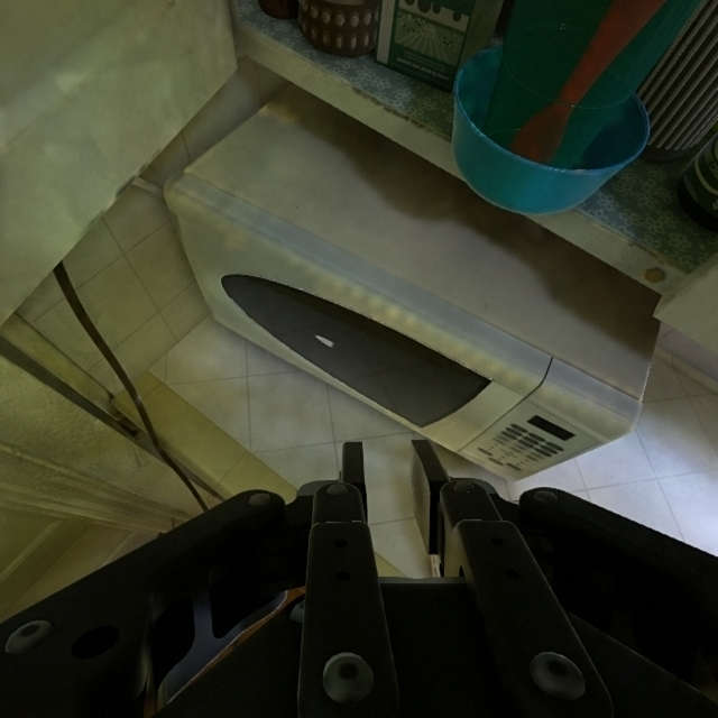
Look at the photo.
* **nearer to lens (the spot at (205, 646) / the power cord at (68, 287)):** the spot at (205, 646)
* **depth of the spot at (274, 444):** 56.0 centimetres
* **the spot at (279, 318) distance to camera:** 48.1 centimetres
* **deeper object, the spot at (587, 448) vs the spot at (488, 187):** the spot at (587, 448)
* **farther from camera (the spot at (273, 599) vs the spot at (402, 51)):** the spot at (402, 51)
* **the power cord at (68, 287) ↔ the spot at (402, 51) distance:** 30.1 centimetres
